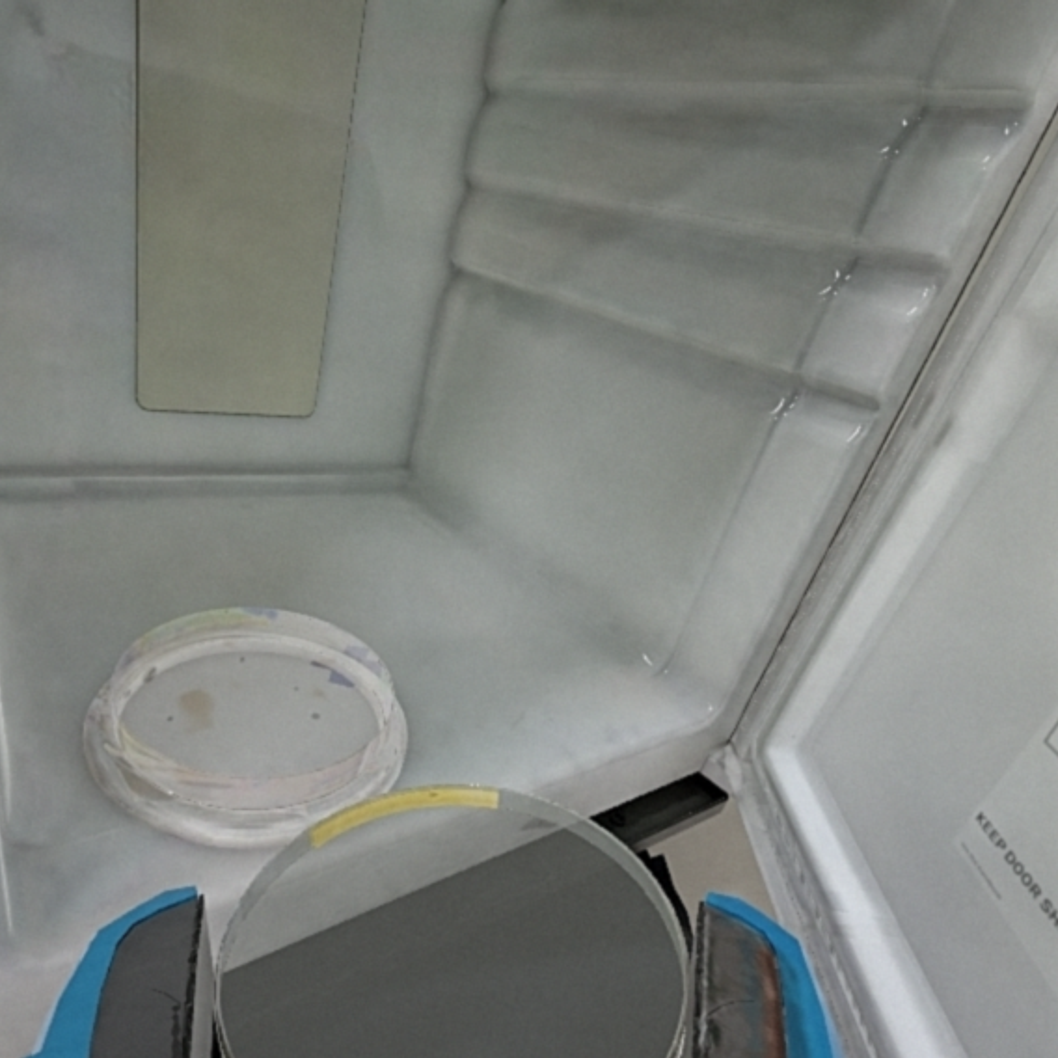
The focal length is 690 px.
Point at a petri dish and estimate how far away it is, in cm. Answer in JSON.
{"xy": [308, 682], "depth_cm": 25.2}
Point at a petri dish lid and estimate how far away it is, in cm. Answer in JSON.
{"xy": [468, 1004], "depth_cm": 12.3}
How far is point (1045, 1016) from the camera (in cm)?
15.2
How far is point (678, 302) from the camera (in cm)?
29.5
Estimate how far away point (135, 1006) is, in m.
0.107
